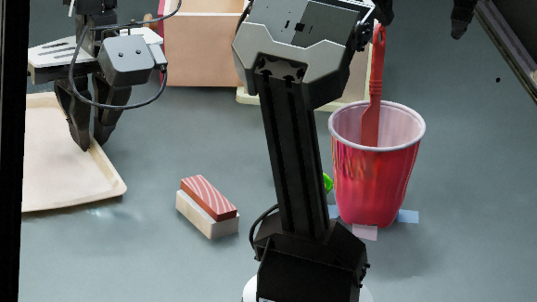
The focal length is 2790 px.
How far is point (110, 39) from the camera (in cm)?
286.3
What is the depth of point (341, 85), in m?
2.322
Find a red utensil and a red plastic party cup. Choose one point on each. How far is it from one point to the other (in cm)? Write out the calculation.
Red utensil: pixel (369, 136), depth ≈ 288.8 cm
Red plastic party cup: pixel (359, 171), depth ≈ 285.2 cm
Difference in the image plane ≈ 4.0 cm
Depth difference = 288.8 - 285.2 = 3.6 cm
Total distance = √(difference in the image plane² + depth difference²) = √(4.0² + 3.6²) = 5.4 cm
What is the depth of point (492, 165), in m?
3.023
